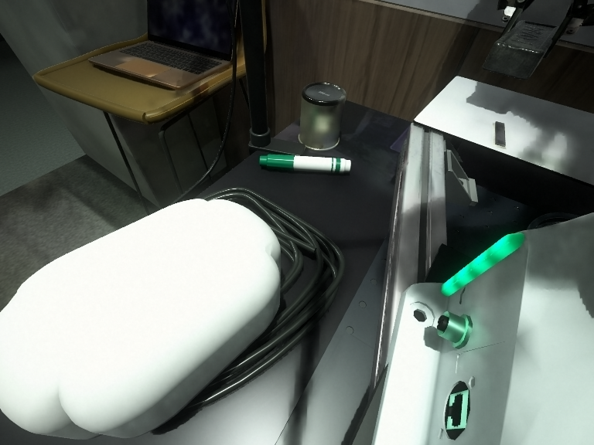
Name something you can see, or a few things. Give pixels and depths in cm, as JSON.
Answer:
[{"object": "white rounded block", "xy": [81, 337], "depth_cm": 12.2}, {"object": "yellow chair", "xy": [59, 77], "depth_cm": 68.1}, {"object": "marker", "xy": [332, 162], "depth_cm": 33.6}, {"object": "metal container", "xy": [326, 127], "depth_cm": 35.3}, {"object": "flat white board", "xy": [549, 124], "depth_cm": 34.5}, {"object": "black cable coil", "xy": [247, 361], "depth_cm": 19.4}]

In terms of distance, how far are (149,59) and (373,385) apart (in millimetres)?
913

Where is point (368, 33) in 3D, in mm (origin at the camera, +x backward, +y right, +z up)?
(-722, 191, 504)

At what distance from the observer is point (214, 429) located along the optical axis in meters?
0.180

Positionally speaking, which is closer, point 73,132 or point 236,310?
point 236,310

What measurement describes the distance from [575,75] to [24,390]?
88.0 cm

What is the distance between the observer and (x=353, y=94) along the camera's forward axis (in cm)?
85.6

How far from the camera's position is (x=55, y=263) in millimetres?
149

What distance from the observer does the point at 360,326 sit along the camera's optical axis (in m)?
0.217

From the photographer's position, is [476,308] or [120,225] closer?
[476,308]

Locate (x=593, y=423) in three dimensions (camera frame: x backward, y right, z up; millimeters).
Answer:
(-74, 80, -55)

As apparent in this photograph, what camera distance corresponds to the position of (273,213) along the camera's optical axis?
28.9cm

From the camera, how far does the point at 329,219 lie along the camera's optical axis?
301 mm

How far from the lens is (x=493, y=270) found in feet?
0.446

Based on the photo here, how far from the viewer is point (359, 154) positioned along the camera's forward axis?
0.378 m

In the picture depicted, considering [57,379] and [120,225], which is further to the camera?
[120,225]

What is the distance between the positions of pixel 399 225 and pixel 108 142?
4.533ft

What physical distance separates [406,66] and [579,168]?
56.1 centimetres
